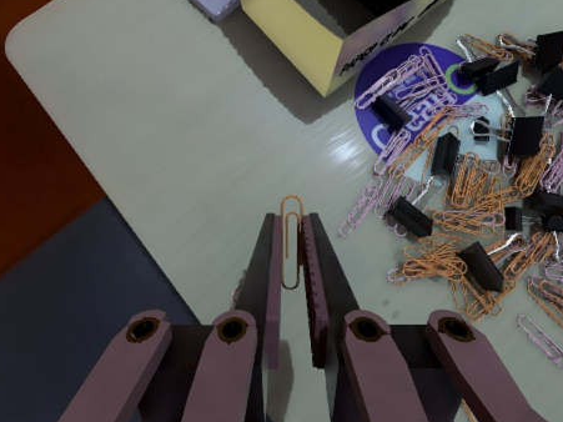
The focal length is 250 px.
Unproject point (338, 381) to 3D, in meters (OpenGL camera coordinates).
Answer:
(0.012, -0.034, -0.053)

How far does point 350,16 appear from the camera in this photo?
0.709 feet

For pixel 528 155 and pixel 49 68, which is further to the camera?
pixel 49 68

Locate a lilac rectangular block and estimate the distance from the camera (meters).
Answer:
(216, 8), 0.215 meters

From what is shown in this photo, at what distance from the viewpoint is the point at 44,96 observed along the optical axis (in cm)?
22.1

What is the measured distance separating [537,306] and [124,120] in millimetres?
373

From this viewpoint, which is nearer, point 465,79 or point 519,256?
point 519,256

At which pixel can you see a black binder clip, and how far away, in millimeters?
(488, 80), 200 millimeters

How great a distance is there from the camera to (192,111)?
0.708 ft

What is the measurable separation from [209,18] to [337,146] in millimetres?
175

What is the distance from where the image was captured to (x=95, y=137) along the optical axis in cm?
21.6

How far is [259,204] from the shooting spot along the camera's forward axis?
20.7 centimetres

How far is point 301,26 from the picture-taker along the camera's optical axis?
163 millimetres

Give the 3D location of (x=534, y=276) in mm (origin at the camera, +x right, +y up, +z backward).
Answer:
(197, -48, -193)

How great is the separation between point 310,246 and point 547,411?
246 mm

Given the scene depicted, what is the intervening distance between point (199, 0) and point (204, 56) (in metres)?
0.053

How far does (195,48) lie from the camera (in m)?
0.221

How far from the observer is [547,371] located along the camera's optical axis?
0.626ft
